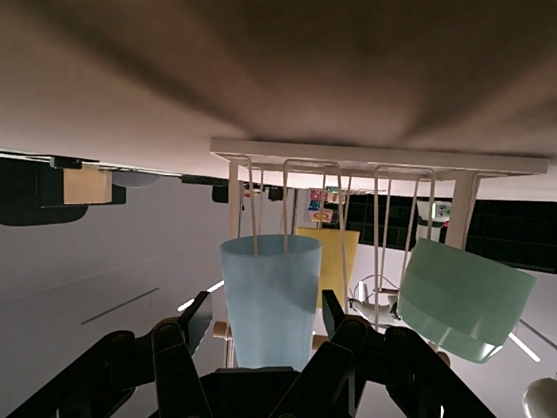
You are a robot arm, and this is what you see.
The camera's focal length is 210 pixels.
State the gripper-frame displacement from the fingertips to the point at (11, 134). [centimetres] Format: JSON Positive means right and down and forward. Answer: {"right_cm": -25, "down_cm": -13, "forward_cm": 6}
Robot self-check: advance 9.3 cm in gripper direction; still short of the point at (458, 242)? Format: JSON Answer: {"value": false}
How much do the fingers need to go left or right to get in line with the white wire cup rack at (458, 228) (centimetres)? Format: JSON Positive means right. Answer: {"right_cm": 17}
With 3 cm more along my pointing direction, would I still be short of the white wire cup rack at (458, 228)? Format: JSON Answer: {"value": true}
What depth would a depth sensor at the camera report for the point at (452, 229) (centimetres)? Format: JSON Answer: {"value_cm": 20}
Move the jaws to point at the point at (458, 242): how far each way (centimetres)? Format: JSON Use signs: + is right and down. Answer: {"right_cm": 17, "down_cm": -3}
Is the point at (452, 229) left or right of the robot hand? Format: JSON Answer: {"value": "right"}
